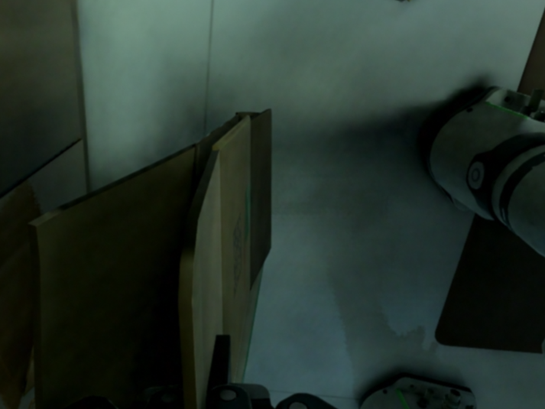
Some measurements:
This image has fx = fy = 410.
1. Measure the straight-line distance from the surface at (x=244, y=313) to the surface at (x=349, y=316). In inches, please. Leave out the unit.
20.7
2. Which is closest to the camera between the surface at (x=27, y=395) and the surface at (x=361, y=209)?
surface at (x=27, y=395)
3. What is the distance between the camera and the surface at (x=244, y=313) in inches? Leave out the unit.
12.0
